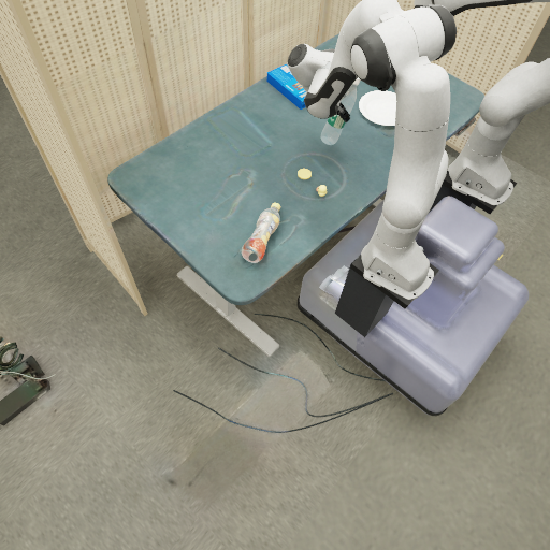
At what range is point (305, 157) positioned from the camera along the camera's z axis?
168.0cm

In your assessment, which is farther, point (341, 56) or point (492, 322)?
point (492, 322)

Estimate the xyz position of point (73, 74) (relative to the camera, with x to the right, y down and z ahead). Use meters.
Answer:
(-0.711, -0.707, 1.664)

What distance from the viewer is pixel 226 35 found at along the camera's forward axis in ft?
6.571

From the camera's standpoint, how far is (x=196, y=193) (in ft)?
5.143

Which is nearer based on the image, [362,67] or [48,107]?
[362,67]

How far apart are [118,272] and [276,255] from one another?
90.1 centimetres

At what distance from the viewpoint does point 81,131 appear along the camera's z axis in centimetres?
184.0

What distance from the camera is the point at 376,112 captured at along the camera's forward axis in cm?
182.3

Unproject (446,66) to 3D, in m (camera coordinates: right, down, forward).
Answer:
(0.879, -1.072, 2.420)

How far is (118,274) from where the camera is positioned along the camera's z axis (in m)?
2.076

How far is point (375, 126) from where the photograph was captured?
5.848 feet

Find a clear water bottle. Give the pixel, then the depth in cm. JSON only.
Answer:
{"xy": [334, 128], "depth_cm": 160.4}

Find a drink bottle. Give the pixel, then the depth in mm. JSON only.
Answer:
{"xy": [264, 230], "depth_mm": 1430}

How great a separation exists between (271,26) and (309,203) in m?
1.075

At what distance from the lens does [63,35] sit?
1552mm

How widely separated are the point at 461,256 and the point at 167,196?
95.9 cm

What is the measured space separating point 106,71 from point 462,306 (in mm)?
1585
